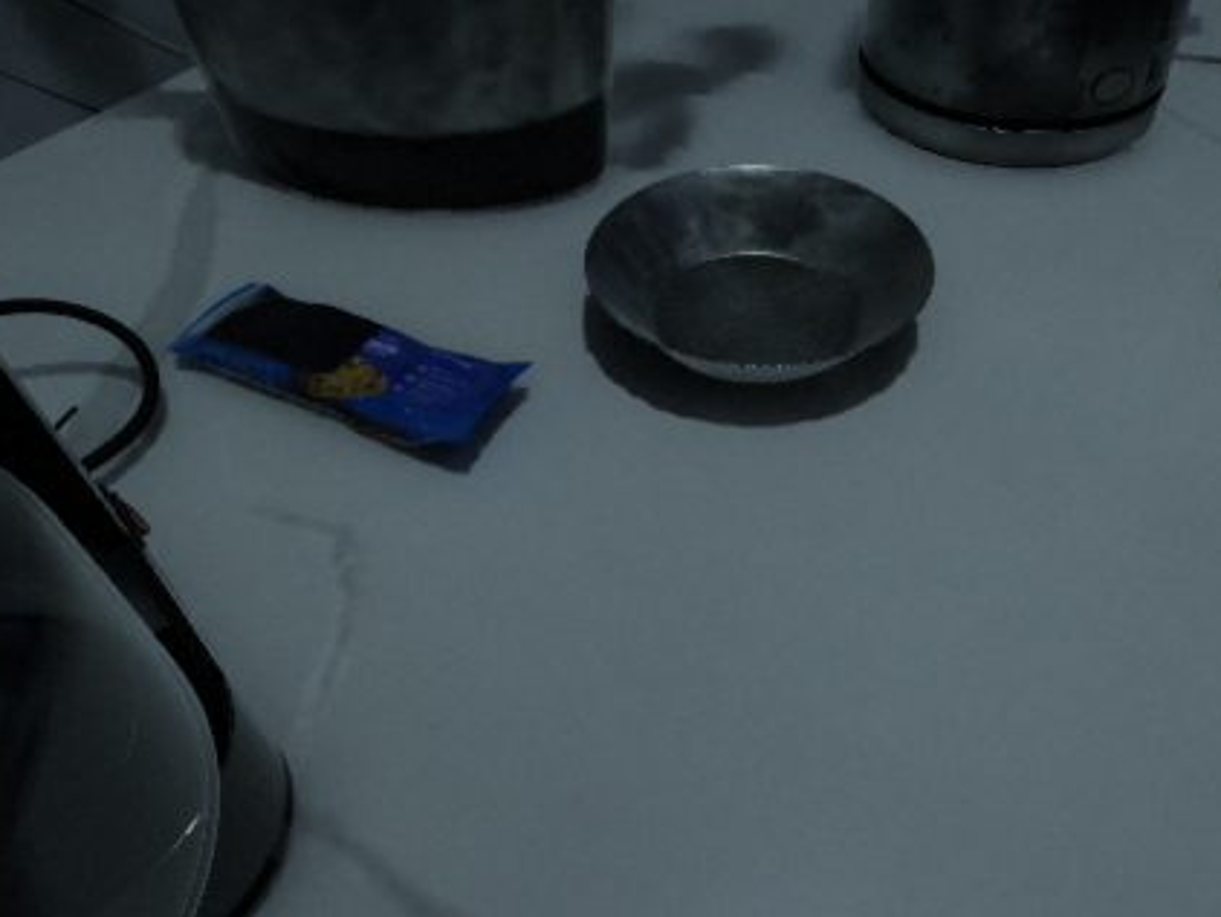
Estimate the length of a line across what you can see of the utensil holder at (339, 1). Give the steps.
Actual size: about 18.7 cm
Edge pixels: (171, 1), (616, 1)
Apparent size = 616 - 171 = 445 px
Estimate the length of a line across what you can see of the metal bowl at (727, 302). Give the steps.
Actual size: about 13.3 cm
Edge pixels: (584, 273), (934, 273)
Apparent size = 934 - 584 = 350 px
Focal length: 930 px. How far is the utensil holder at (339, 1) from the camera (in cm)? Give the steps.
Distance from the camera = focal length * actual size / apparent size = 930 * 18.7 / 445 = 39.1 cm
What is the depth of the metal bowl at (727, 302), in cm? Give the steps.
Distance from the camera = focal length * actual size / apparent size = 930 * 13.3 / 350 = 35.3 cm
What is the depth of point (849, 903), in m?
0.225
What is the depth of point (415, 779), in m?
0.247
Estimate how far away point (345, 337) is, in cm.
35.2
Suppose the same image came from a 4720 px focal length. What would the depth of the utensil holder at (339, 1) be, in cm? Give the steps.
Distance from the camera = focal length * actual size / apparent size = 4720 * 18.7 / 445 = 198.3 cm
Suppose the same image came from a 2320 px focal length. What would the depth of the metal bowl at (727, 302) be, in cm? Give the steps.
Distance from the camera = focal length * actual size / apparent size = 2320 * 13.3 / 350 = 88.2 cm
